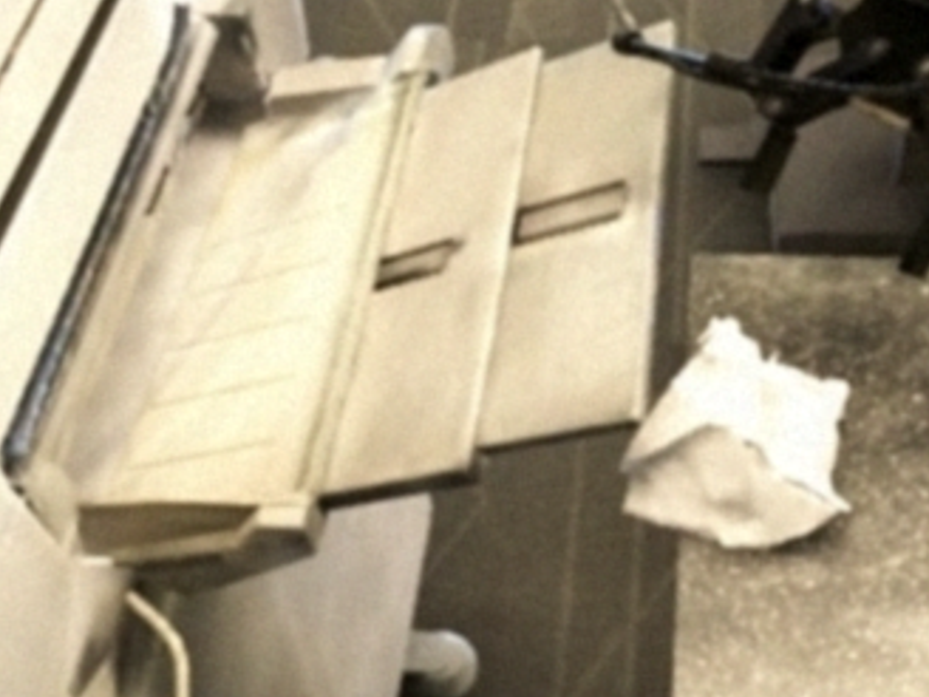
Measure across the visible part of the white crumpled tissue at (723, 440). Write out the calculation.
Physical size ≈ 10.2 cm
Edges: (657, 403), (844, 509)
Size in the image = √((844 − 657)² + (509 − 403)²) = 215 px
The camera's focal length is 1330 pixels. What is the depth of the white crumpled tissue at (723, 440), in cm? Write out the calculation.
Depth = focal length × physical size ÷ size in the image = 1330 × 10.2 ÷ 215 = 63.1 cm
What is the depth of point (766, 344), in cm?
73.5
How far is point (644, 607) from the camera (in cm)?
155.4
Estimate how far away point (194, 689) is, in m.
0.899
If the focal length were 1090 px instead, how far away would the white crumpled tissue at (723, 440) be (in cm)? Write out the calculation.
Depth = focal length × physical size ÷ size in the image = 1090 × 10.2 ÷ 215 = 51.7 cm
